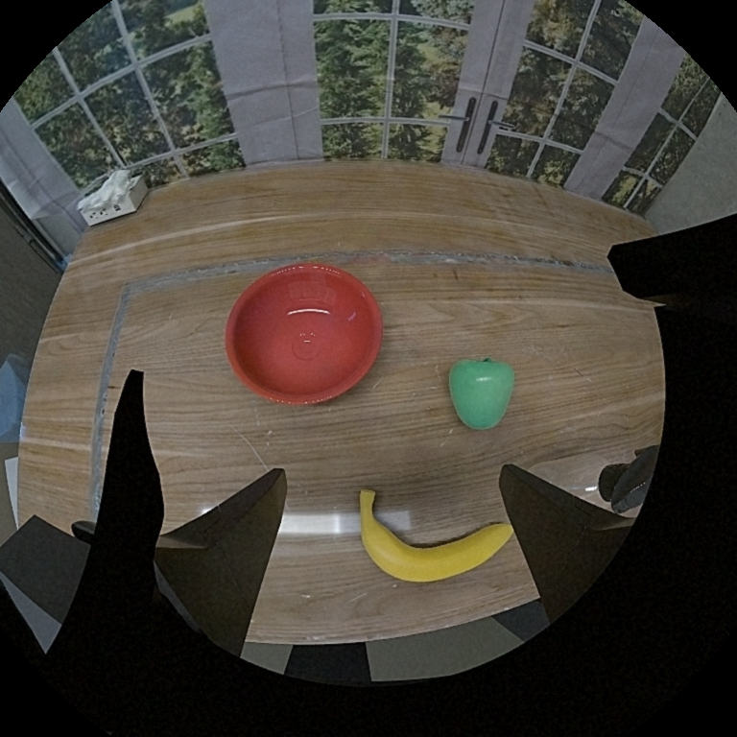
What's the front-to-back distance from the crumpled tissue seen at (119, 185) to the point at (537, 166), relative to the camera (meters)? Round it.
~0.14 m.
For this image, is the point at (394, 443) less than 0.41 m away from the camera? True or false?
True.
Give the range difference of the point at (440, 255) relative to the banana seen at (385, 557). Give it in meters. Round it.
~0.17 m.
I want to know how far the point at (319, 669) is from the camera. Give it in meters. Round it.
~0.33 m.
Hey, which is nearer the camera, the red bowl seen at (290, 352) or the green apple seen at (493, 386)?
The green apple.
